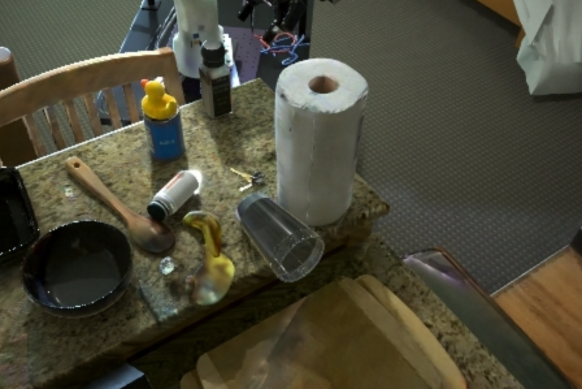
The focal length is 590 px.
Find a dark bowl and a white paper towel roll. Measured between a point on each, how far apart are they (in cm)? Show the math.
Dark bowl: at (91, 262), depth: about 105.5 cm
White paper towel roll: at (322, 181), depth: about 104.4 cm
Gap in the image plane: about 43.5 cm
Depth gap = 105.5 - 104.4 = 1.1 cm
Straight-line distance = sqrt(gap in the image plane^2 + depth gap^2) = sqrt(43.5^2 + 1.1^2) = 43.5 cm
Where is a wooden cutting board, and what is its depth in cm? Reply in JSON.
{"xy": [446, 374], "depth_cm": 104.7}
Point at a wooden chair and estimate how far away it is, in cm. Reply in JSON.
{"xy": [85, 72], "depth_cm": 133.3}
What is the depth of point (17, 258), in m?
1.05
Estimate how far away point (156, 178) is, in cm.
120.7
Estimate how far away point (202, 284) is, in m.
1.02
